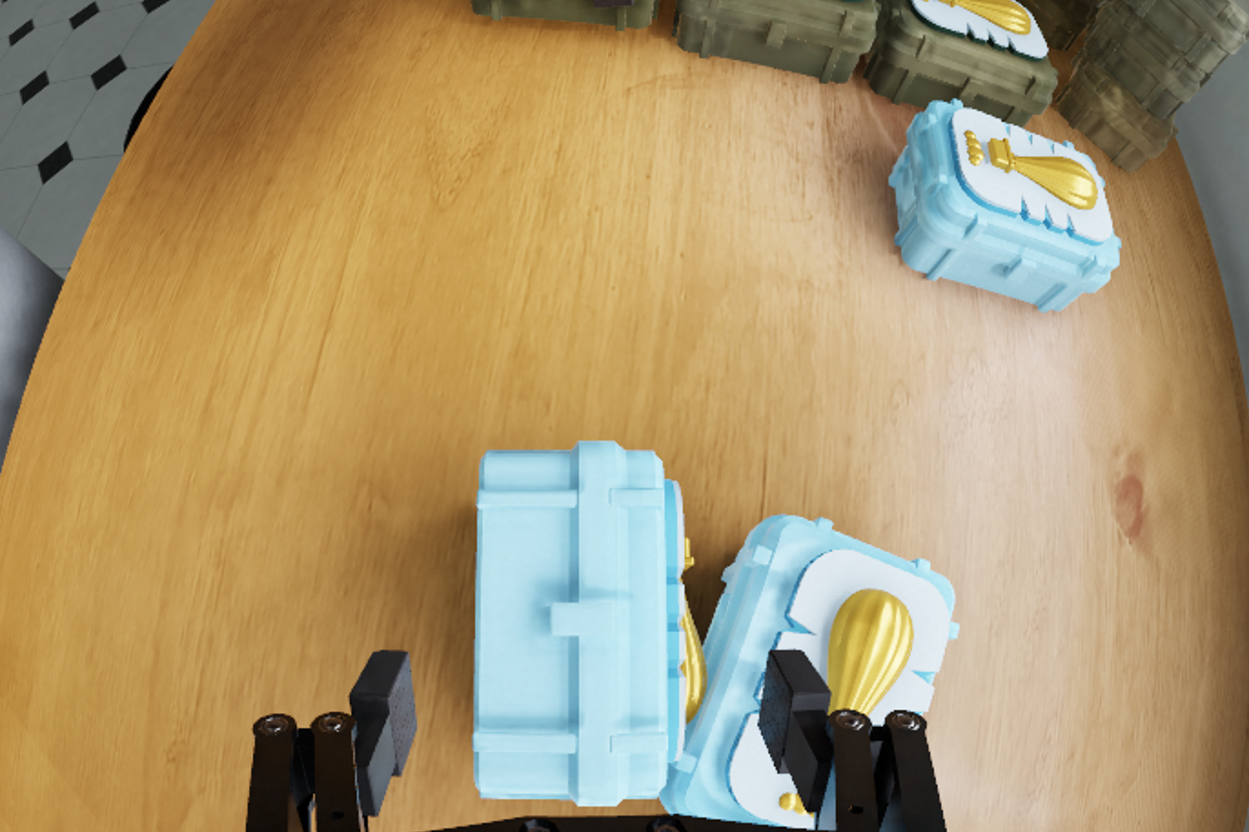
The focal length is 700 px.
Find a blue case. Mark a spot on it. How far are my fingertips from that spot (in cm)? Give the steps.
Where the fingertips would meet: at (589, 695), depth ≈ 13.2 cm
Blue case: at (614, 707), depth ≈ 16.5 cm
Forward = object depth − fingertip depth = 16.5 − 13.2 = 3.3 cm
Right of the fingertips ≈ 0.7 cm
Down from the fingertips ≈ 1.2 cm
Total distance = √(forward² + right² + down²) = √(3.3² + 0.7² + 1.2²) = 3.6 cm
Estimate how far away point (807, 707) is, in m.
0.116
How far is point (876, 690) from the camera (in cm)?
17.1
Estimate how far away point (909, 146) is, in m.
0.251
